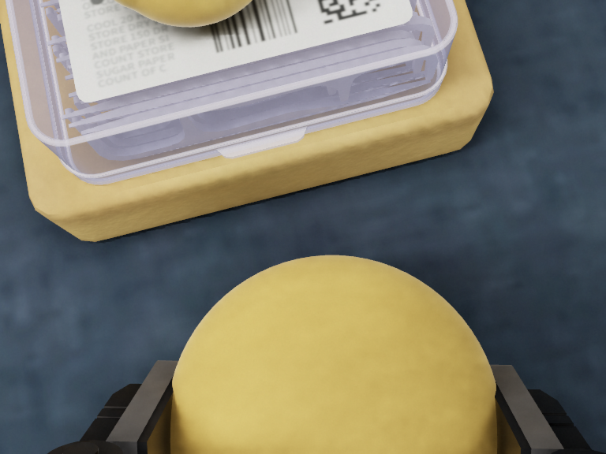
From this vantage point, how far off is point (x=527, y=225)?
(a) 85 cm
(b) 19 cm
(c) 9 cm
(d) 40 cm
b

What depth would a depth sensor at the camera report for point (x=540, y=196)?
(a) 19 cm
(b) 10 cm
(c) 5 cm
a

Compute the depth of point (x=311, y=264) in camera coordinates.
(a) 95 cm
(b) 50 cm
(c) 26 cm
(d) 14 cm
d

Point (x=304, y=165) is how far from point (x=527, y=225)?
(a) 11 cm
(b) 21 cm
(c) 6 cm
c

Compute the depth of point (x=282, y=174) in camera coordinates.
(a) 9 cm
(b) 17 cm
b

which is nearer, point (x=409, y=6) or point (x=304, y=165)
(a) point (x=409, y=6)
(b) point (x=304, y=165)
a

